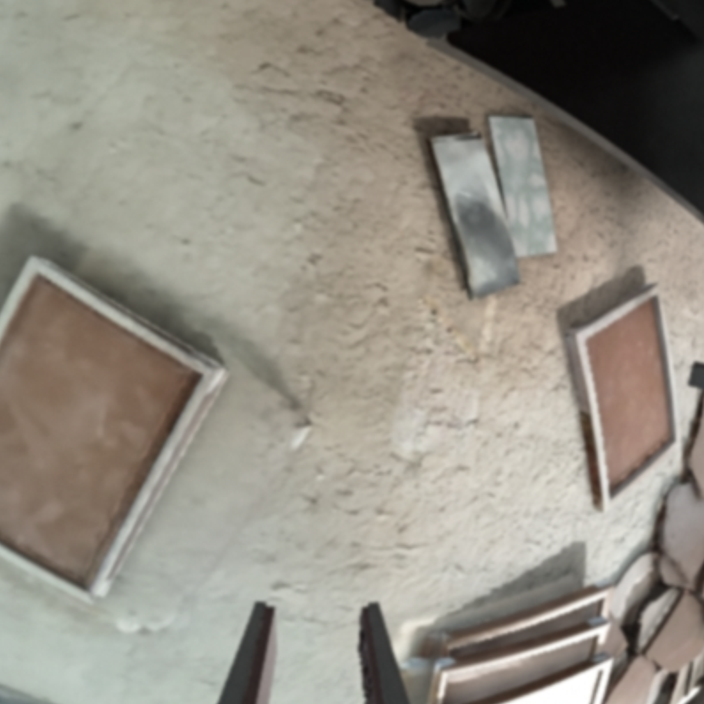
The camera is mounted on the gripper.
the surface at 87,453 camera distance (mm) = 255
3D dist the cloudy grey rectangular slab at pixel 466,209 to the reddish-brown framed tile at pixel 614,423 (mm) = 253
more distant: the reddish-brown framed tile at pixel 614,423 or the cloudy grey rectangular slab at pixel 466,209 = reddish-brown framed tile
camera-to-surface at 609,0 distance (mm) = 222
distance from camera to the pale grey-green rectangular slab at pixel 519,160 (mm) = 354
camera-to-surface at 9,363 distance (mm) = 234
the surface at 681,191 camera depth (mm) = 250
